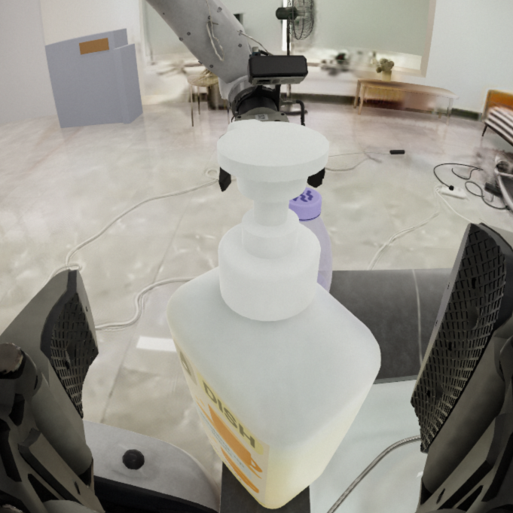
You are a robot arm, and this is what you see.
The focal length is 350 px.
Q: I need to know whether the spot at (x=248, y=477) is less than 9 centimeters from the hand's fingertips. True or false?
A: false
Q: Could you tell me the side and height adjustment to line the gripper up with the spot at (x=212, y=385)? [cm] Round it.
A: left by 2 centimeters / down by 7 centimeters
Q: How far does the hand need to go straight ahead to be even with the spot at (x=212, y=385)? [cm] Round it.
A: ~1 centimeter
